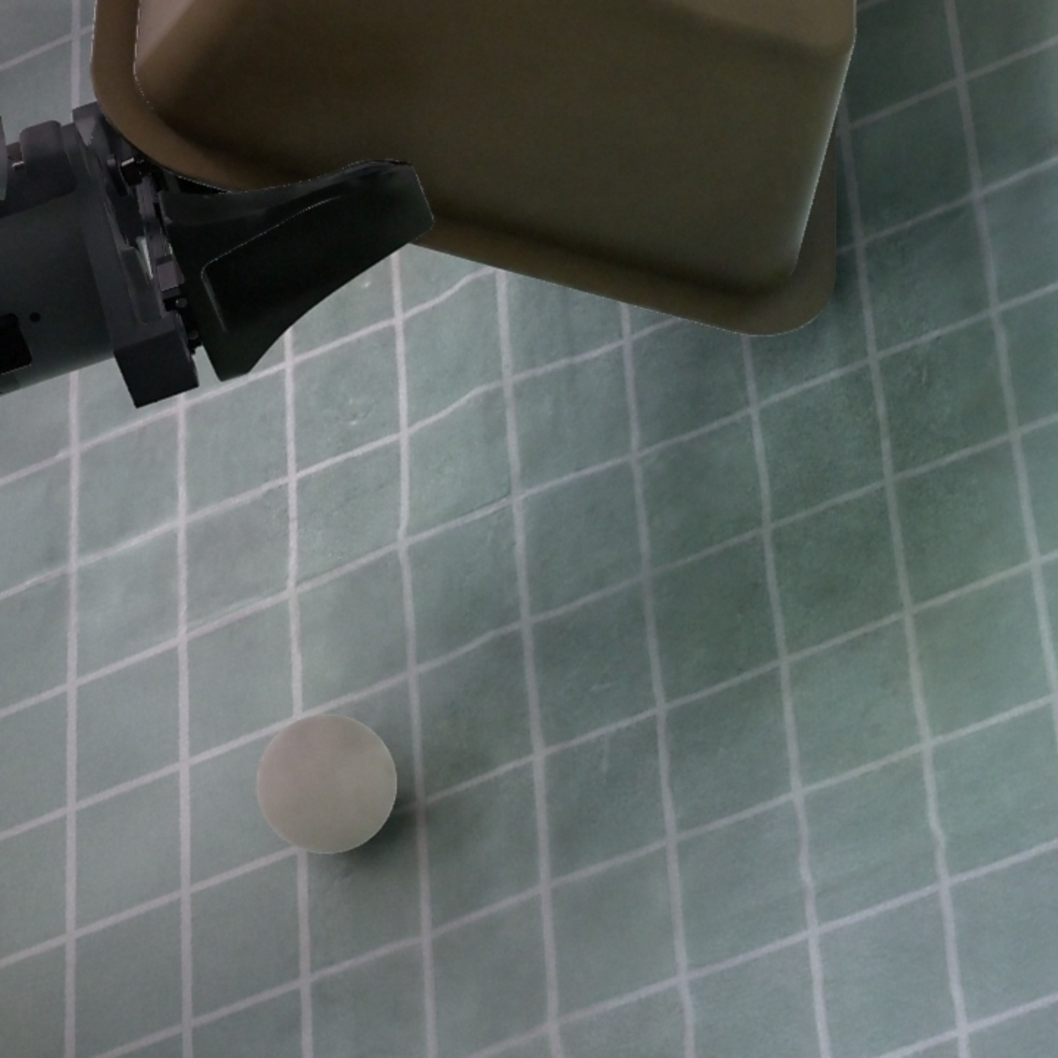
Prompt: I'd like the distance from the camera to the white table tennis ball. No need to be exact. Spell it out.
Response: Five feet

